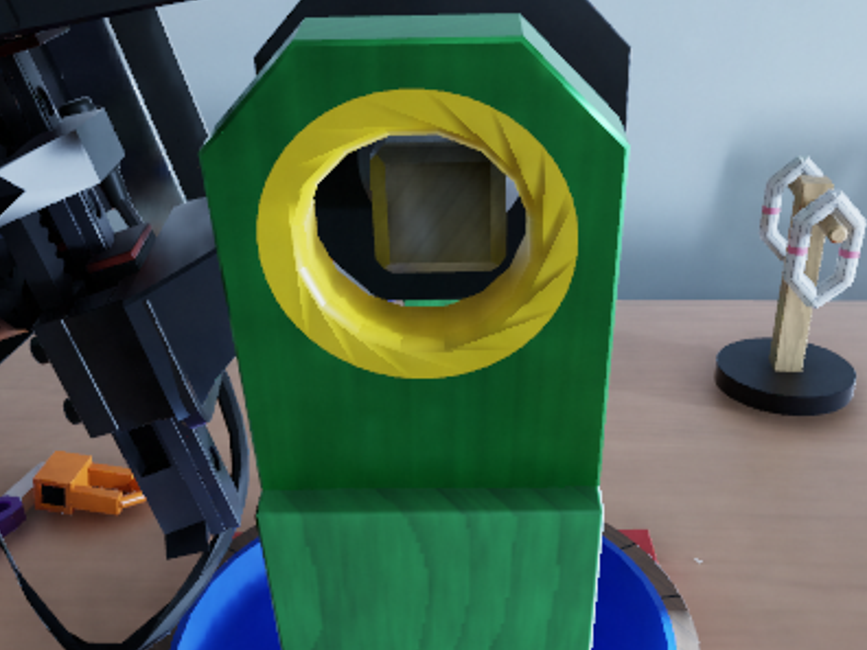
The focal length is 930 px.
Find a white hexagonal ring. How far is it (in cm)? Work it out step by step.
Pixel: (800, 281)
Endpoints: (810, 305), (836, 190)
Size in pixels = sqrt((836 - 810)^2 + (305 - 190)^2) = 118 px
Real size: about 4.7 cm
Depth = focal length * real size / size in pixels = 930 * 4.7 / 118 = 37.0 cm
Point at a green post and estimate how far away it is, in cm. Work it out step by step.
Pixel: (487, 609)
Endpoints: (258, 504), (602, 504)
Size in pixels = 602 - 258 = 344 px
Real size: about 2.8 cm
Depth = focal length * real size / size in pixels = 930 * 2.8 / 344 = 7.6 cm
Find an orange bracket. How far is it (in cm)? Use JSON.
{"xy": [55, 482], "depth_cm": 33.6}
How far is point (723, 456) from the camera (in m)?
0.371
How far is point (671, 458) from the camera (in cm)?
37.0
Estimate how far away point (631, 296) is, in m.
1.979
